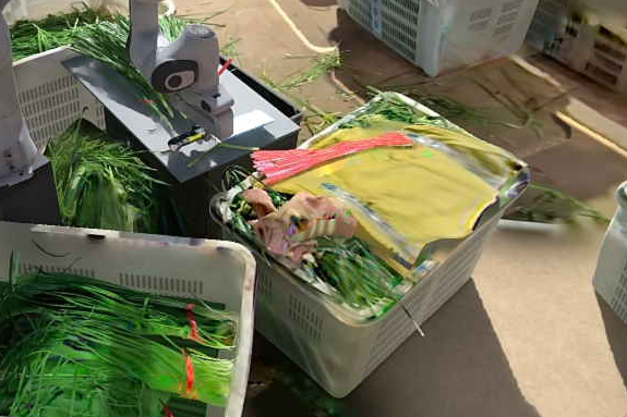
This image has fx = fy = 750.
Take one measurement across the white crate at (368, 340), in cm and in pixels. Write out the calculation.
Real size ≈ 52.0 cm
Edges: (210, 214), (380, 362)
Size in the image = √((380 - 210)² + (362 - 214)²) = 225 px
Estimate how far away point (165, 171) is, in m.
2.067
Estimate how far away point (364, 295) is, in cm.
146.8
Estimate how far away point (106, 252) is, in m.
1.582
